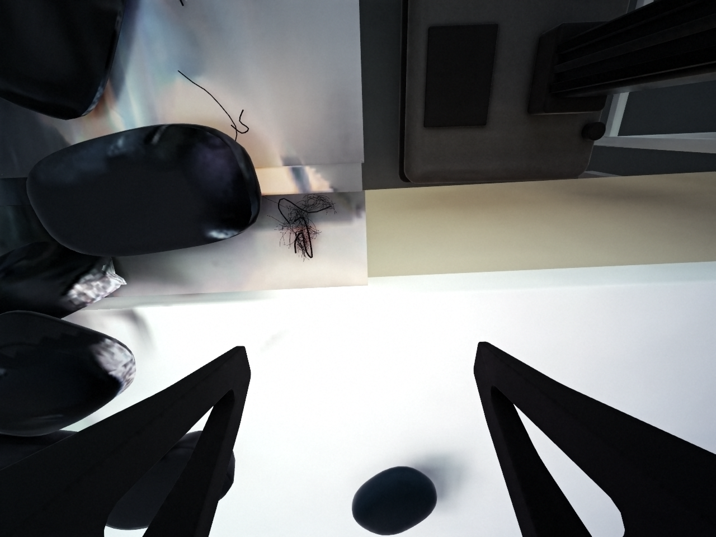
**How far would my fingertips travel in a straight line to get to pixel <377, 497>?**
0.288 m

**How much should the hand move in the plane at right angles to the fingers to point right at the black pouch at <112, 179>?**
0.160 m left, then 0.040 m up

**For alignment with pixel <15, 99>, is a left correction of the hand required? (yes/no)**
yes

**If we only count the gripper's forward direction, how far is the black pouch at <112, 179> from the fingertips?**
0.120 m

